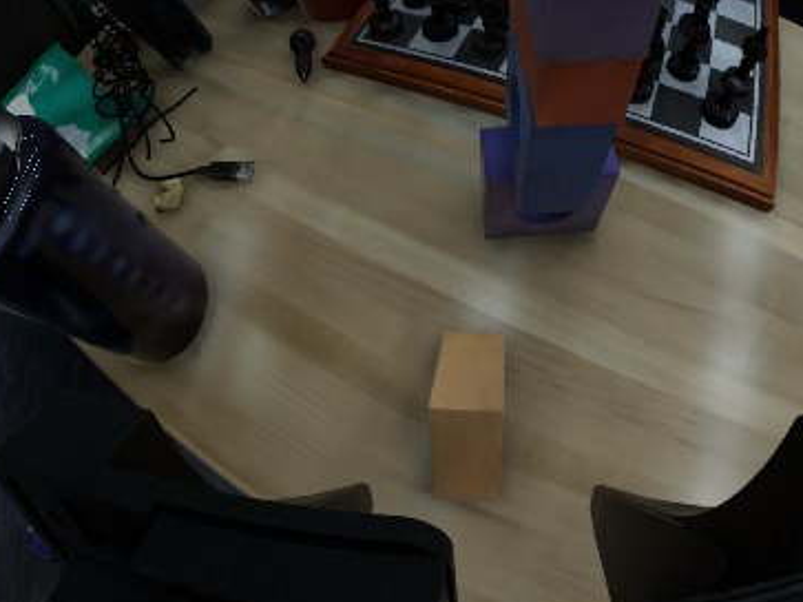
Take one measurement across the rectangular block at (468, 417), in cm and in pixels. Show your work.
Real span ~ 3.6 cm
Endpoints: (429, 417), (501, 417)
Span in pixels = 501 - 429 = 72 px
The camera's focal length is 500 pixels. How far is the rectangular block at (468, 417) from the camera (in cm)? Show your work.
Distance from the camera = focal length * real span / span in pixels = 500 * 3.6 / 72 = 25.0 cm
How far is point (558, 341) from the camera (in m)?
0.300
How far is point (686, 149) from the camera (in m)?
0.334
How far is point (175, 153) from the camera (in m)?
0.377
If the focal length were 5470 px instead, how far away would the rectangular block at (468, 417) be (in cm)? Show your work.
Distance from the camera = focal length * real span / span in pixels = 5470 * 3.6 / 72 = 273.5 cm
